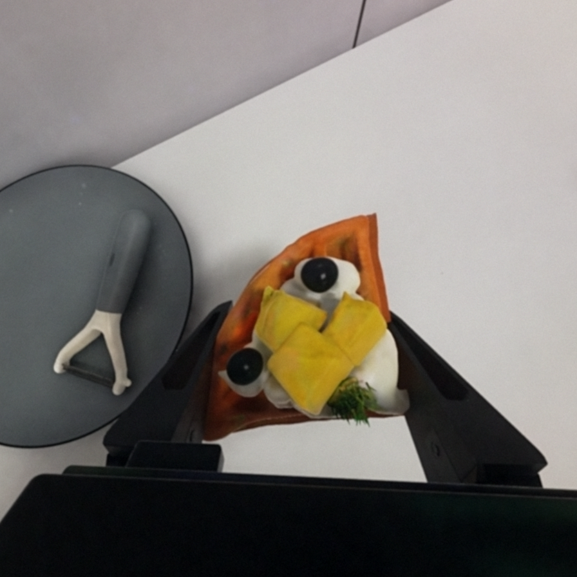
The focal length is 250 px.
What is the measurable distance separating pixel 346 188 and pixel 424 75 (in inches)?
5.70

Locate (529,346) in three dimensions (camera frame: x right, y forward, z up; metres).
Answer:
(0.185, 0.203, -0.044)

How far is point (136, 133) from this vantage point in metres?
0.217

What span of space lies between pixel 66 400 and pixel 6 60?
0.765 ft

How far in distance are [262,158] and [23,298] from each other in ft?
0.813

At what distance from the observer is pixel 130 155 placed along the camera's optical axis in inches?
9.18

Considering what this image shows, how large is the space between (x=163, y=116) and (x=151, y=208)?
90 mm

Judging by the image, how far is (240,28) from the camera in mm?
185

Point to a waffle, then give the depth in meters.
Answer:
(293, 319), 0.073 meters

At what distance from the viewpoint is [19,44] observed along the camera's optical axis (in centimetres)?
13.5

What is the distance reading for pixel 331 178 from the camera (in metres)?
0.227

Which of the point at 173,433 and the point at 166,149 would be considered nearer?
the point at 173,433

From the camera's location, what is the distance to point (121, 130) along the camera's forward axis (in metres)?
0.208

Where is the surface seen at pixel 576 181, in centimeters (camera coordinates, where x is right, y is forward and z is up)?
(24.7, 22.4, 9.3)

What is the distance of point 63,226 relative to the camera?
213 millimetres

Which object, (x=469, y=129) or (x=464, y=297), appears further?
(x=469, y=129)

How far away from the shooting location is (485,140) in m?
0.232

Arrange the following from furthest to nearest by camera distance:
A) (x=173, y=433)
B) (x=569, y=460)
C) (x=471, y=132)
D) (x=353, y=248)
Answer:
1. (x=471, y=132)
2. (x=569, y=460)
3. (x=353, y=248)
4. (x=173, y=433)
